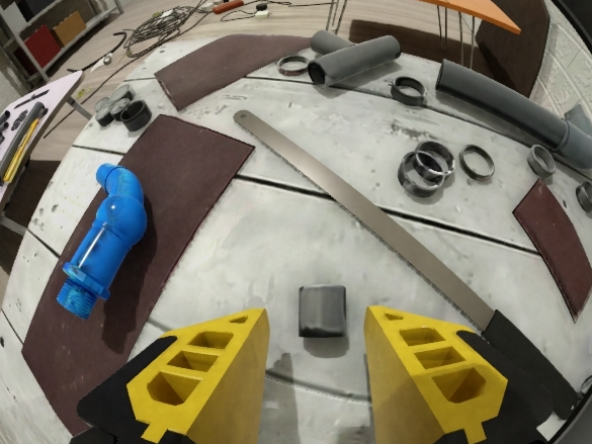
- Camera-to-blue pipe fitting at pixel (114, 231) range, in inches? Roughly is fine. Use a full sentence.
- The distance between the lens and the blue pipe fitting at pixel (114, 231) is 5 in.
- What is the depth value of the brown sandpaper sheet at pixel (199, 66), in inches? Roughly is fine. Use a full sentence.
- The distance from the camera to the brown sandpaper sheet at pixel (199, 66) is 9 in.
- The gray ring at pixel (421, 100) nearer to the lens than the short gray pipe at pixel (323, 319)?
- No
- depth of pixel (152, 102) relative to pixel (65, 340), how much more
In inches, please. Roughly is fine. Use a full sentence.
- The difference in camera distance, pixel (152, 102) minus pixel (65, 340), is 3 in.
